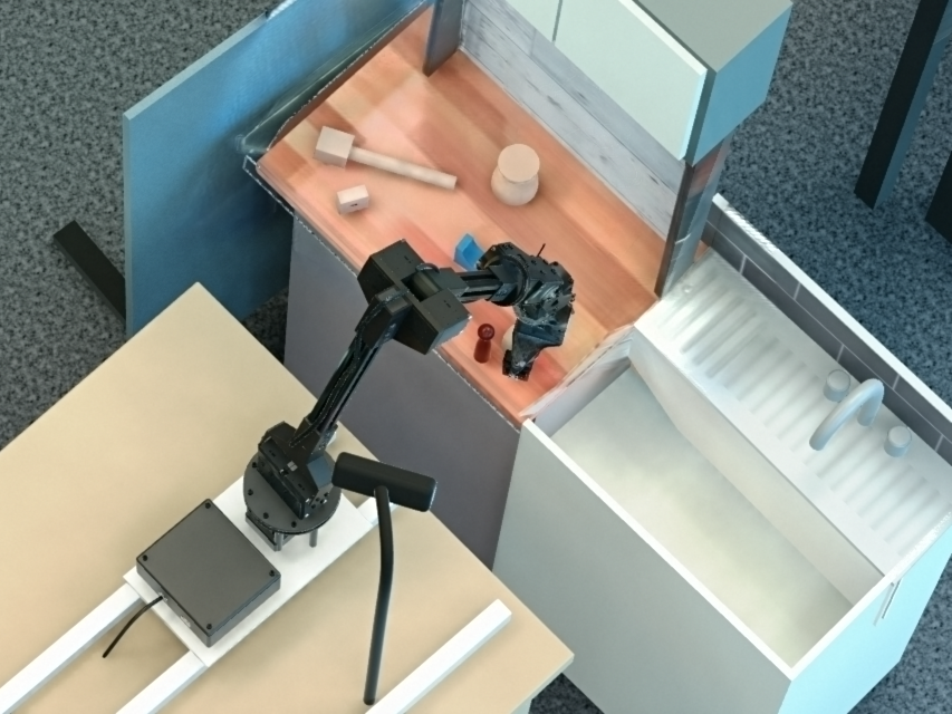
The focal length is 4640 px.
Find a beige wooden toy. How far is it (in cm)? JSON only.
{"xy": [333, 152], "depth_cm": 454.9}
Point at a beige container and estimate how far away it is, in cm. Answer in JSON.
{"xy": [519, 165], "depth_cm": 452.4}
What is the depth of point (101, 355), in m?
5.059
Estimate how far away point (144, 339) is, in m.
4.467
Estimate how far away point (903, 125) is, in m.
4.949
